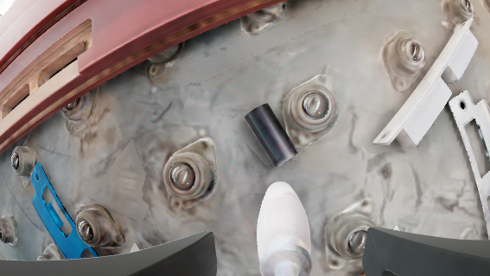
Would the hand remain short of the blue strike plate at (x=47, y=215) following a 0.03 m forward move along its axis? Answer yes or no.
yes
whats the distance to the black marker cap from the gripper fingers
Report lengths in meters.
approximately 0.070 m
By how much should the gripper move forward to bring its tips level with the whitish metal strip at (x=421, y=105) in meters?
approximately 0.061 m
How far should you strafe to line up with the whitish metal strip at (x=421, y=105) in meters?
0.079 m right
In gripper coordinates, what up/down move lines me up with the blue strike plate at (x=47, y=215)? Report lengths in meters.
0.046 m down
